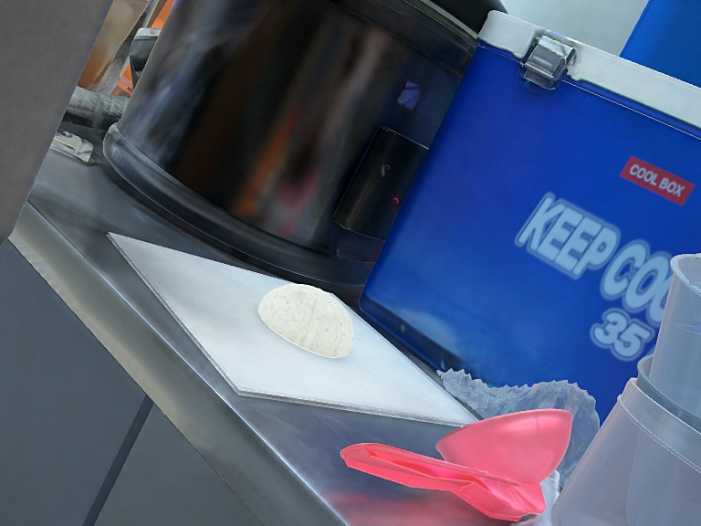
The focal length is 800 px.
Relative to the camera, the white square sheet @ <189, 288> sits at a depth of 67.1 cm.
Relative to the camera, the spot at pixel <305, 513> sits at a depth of 46.2 cm.
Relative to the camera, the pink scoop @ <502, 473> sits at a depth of 54.5 cm.
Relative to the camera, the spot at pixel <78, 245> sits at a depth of 65.1 cm.
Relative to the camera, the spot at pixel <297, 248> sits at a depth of 86.6 cm.
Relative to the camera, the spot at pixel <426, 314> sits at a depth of 83.7 cm.
